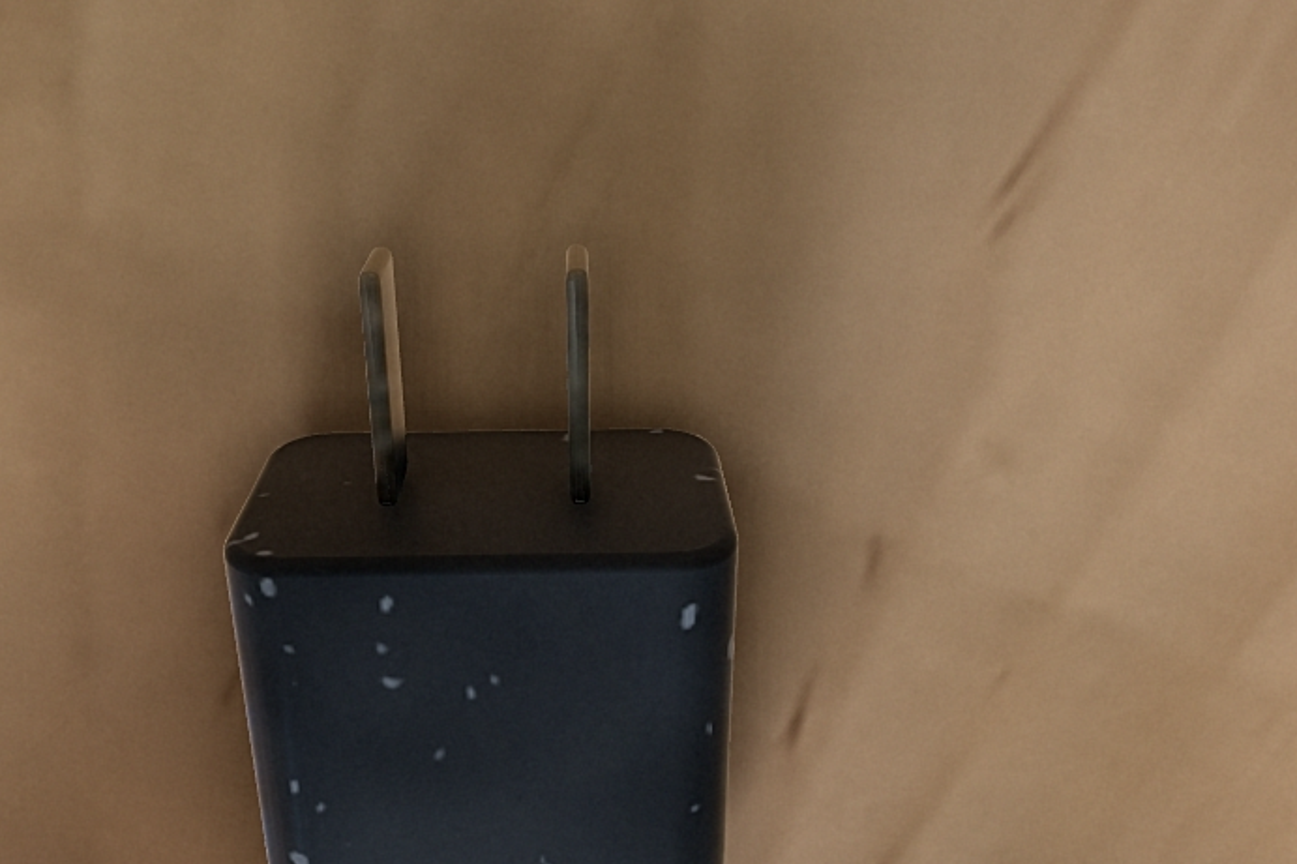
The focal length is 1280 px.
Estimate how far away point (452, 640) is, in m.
0.08
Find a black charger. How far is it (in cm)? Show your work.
Position in the image: (462, 739)
Endpoints: (238, 660), (734, 652)
Size in the image = sqrt((734 - 238)**2 + (660 - 652)**2) = 496 px
Actual size ~ 3.1 cm
Distance from the camera = focal length * actual size / size in the image = 1280 * 3.1 / 496 = 8.0 cm
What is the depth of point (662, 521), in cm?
8.2
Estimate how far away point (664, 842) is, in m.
0.09
